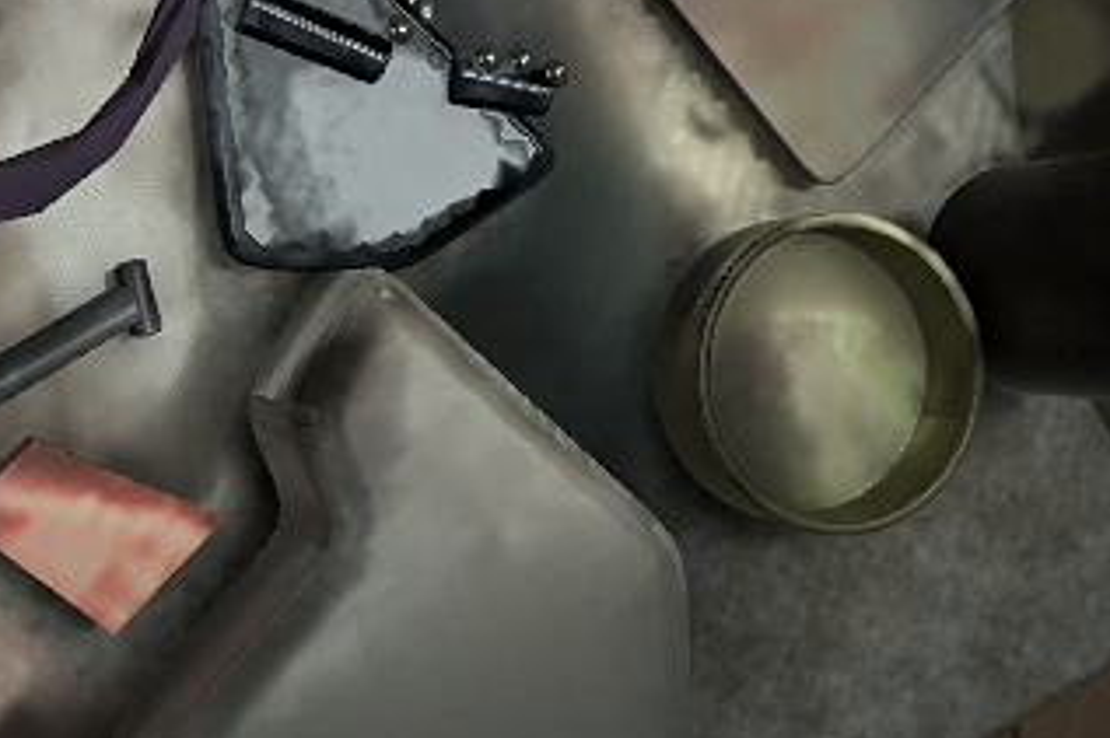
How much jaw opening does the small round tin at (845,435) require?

0.064 m

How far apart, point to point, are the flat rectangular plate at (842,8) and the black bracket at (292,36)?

0.117 m

